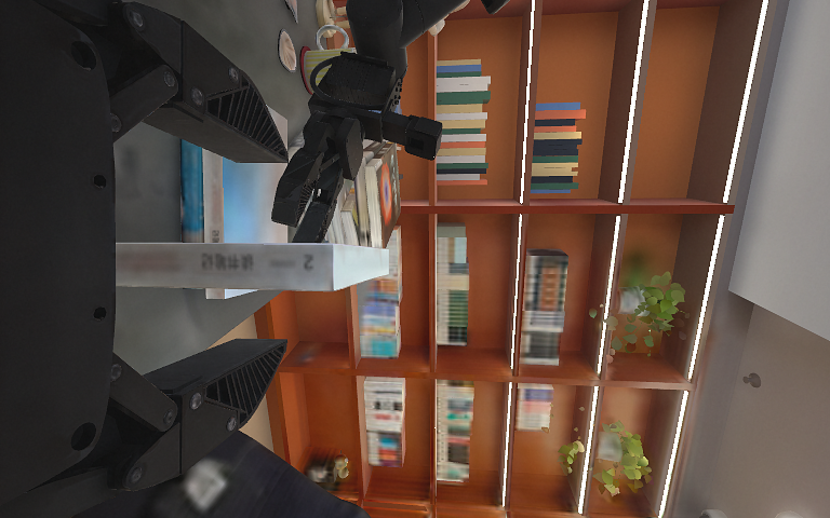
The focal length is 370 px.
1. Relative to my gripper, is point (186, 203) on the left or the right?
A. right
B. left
B
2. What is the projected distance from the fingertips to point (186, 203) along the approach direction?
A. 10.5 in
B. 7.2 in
B
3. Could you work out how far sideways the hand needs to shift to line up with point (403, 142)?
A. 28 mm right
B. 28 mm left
A
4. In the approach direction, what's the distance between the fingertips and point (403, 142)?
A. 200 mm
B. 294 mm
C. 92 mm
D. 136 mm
B
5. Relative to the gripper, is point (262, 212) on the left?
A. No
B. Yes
B
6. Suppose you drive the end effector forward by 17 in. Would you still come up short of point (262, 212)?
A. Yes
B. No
B
